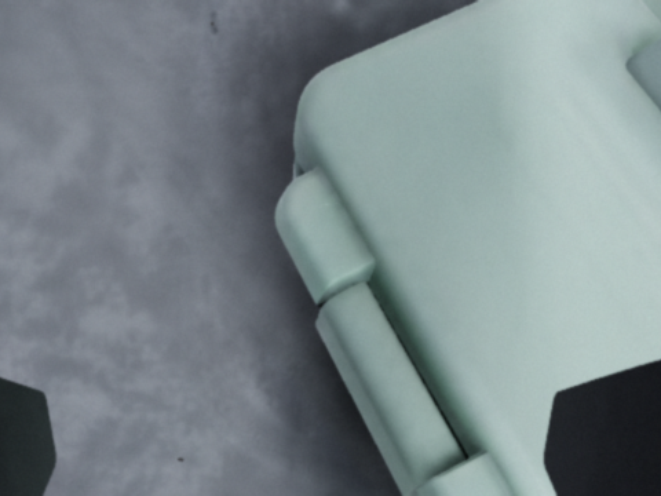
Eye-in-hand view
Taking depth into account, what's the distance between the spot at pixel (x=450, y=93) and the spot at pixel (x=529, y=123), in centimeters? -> Around 3.4 cm.
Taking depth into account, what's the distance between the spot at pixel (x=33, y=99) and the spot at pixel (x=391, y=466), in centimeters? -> Around 27.6 cm.
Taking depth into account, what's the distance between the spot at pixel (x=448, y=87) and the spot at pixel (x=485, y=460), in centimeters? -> Around 14.9 cm.
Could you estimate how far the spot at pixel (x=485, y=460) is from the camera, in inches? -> 10.5 in, roughly.
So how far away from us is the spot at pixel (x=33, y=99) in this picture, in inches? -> Roughly 16.1 in from the viewpoint.
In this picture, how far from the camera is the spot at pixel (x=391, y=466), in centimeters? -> The spot at pixel (x=391, y=466) sits about 29.6 cm away.
